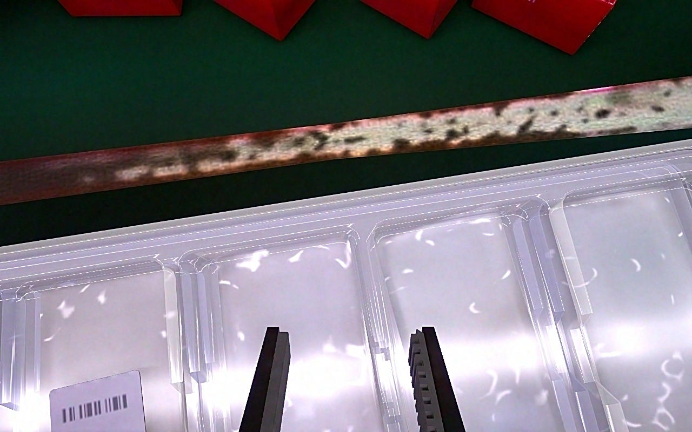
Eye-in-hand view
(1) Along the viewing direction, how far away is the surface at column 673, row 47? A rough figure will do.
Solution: Approximately 26 cm.
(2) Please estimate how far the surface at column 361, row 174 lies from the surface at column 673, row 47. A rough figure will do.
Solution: Approximately 21 cm.
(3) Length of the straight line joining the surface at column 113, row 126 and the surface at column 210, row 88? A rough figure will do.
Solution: 6 cm
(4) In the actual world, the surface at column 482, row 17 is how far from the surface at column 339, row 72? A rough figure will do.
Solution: About 10 cm apart.
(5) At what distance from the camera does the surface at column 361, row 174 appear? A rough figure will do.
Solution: Maybe 24 cm.
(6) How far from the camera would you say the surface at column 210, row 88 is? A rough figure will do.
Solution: 26 cm, roughly.
